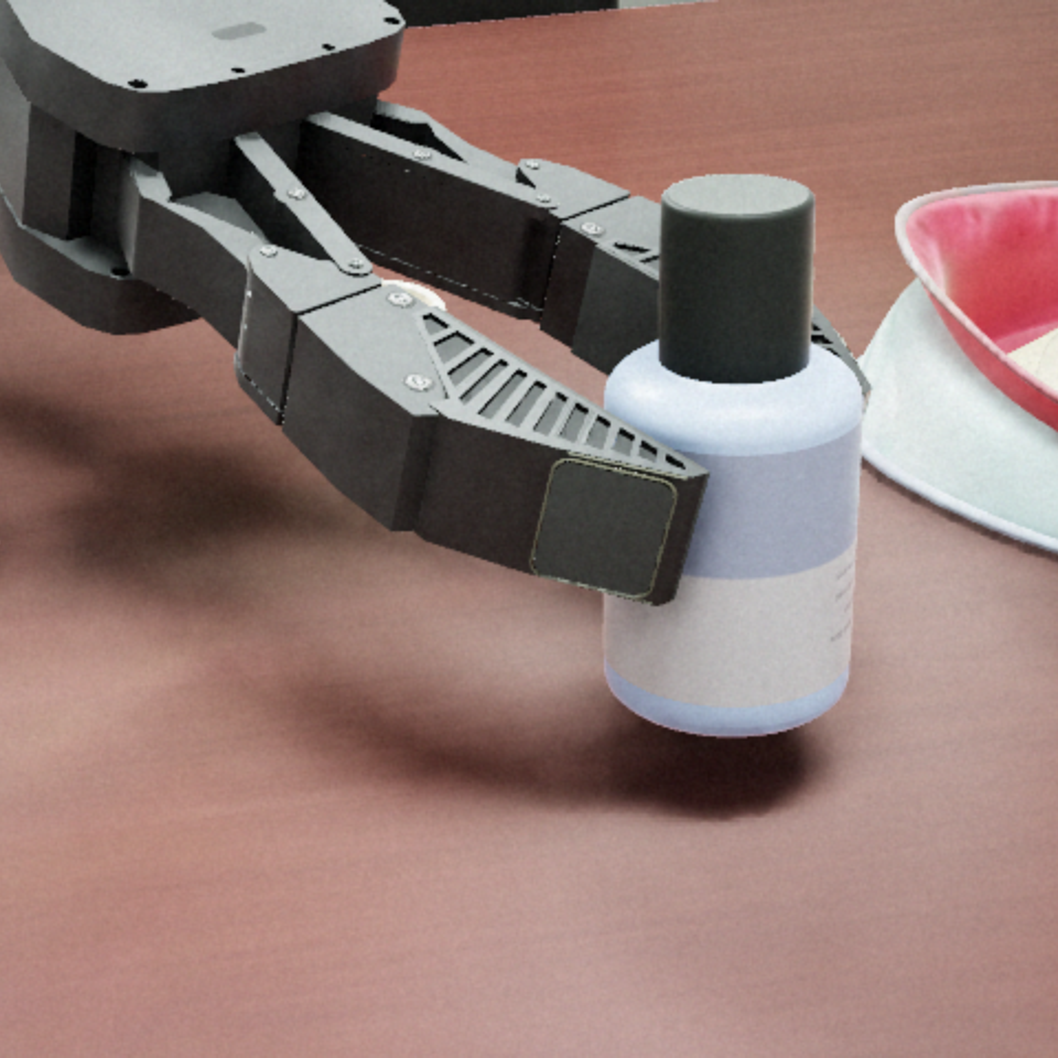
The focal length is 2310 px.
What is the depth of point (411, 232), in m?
0.471
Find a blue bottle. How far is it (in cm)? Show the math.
Pixel: (774, 660)
Edges: (724, 735), (734, 385)
Span in pixels = √((734 - 724)² + (735 - 385)²) = 350 px
True span ≈ 6.4 cm
Depth = focal length × true span / span in pixels = 2310 × 6.4 / 350 = 42.2 cm
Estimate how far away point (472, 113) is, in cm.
78.8
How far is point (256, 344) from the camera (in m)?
0.423
